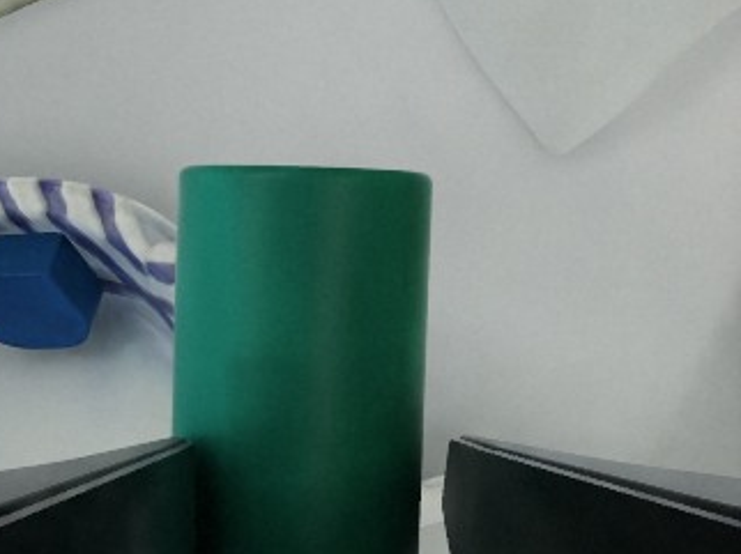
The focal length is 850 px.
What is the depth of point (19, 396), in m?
0.240
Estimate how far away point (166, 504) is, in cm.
7.4
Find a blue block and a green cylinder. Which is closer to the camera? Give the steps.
Blue block: pixel (21, 283), depth: about 20.9 cm
Green cylinder: pixel (300, 454), depth: about 8.5 cm
Depths: 8.5 < 20.9
Closer: green cylinder
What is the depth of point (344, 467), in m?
0.086
